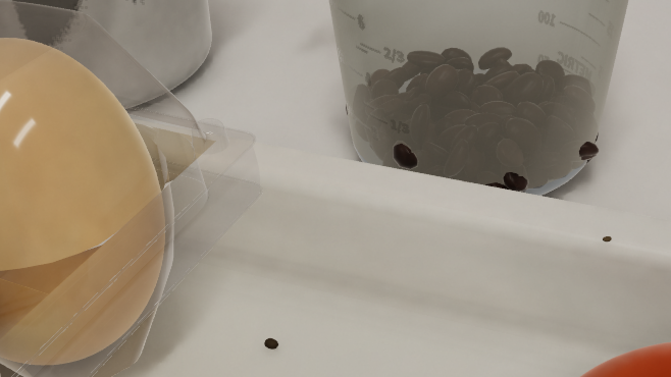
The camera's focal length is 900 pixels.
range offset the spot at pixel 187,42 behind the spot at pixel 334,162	9.5 cm
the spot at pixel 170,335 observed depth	19.4 cm
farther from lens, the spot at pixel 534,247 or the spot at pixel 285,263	the spot at pixel 285,263
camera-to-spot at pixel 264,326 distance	19.4 cm
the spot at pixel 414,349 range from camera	18.5 cm
